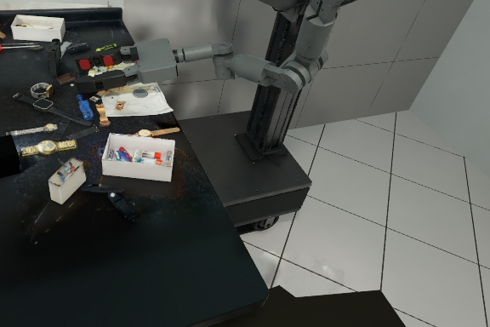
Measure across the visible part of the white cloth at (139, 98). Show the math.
Actual span ≈ 19.5 cm
Edges: (102, 102), (164, 97)
Span in pixels = √((164 - 102)² + (102 - 97)²) = 62 px
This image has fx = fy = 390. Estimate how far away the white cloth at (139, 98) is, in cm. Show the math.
Distance from the camera = focal length · actual span / span in pixels = 390 · 19.5 / 62 = 122.7 cm
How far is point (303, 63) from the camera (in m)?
1.06
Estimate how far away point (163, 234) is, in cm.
87.0
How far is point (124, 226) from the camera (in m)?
0.87
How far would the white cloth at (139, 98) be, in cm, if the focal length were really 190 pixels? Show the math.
Distance from the camera = focal length · actual span / span in pixels = 190 · 19.5 / 62 = 59.8 cm
